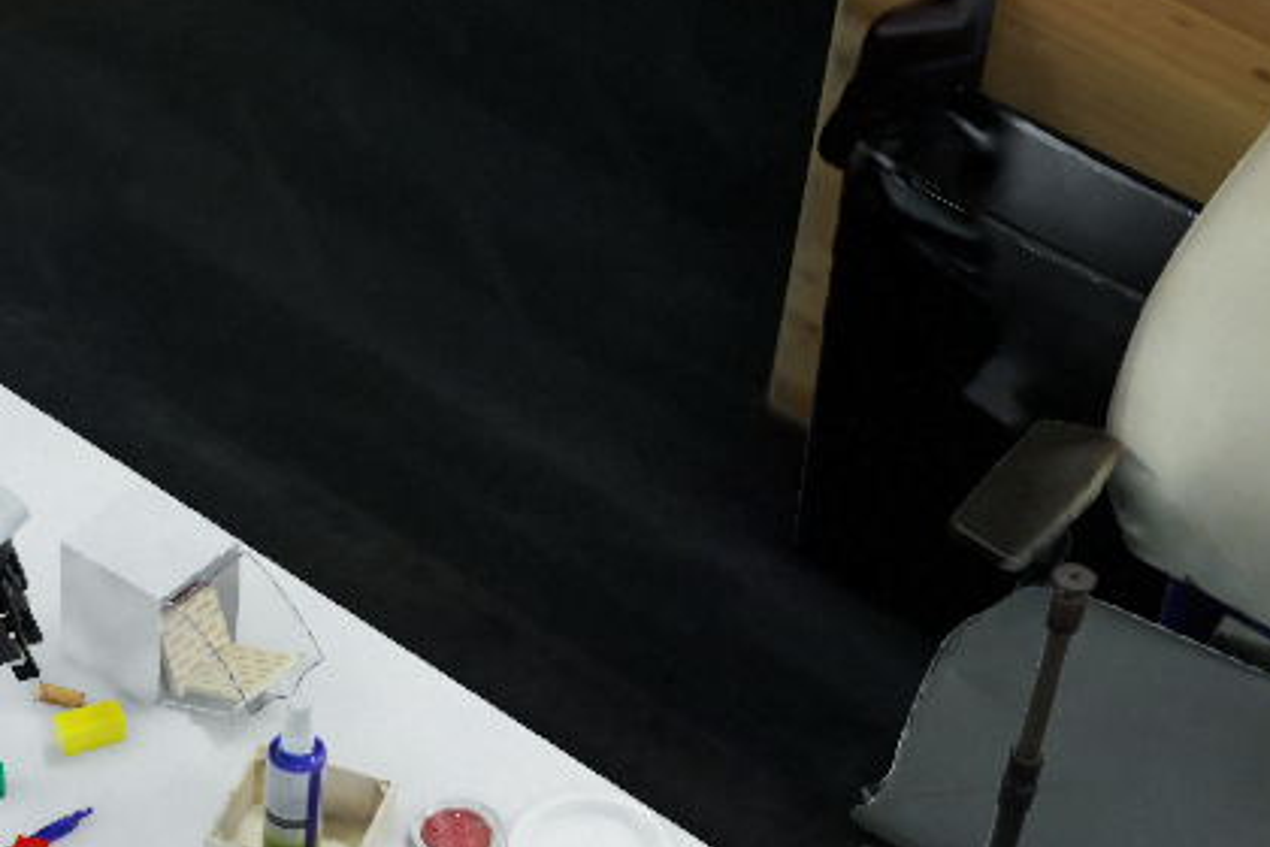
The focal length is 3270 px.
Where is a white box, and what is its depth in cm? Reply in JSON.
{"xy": [131, 609], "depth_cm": 297.6}
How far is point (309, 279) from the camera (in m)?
4.884
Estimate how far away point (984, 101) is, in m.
4.225
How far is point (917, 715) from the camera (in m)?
3.504
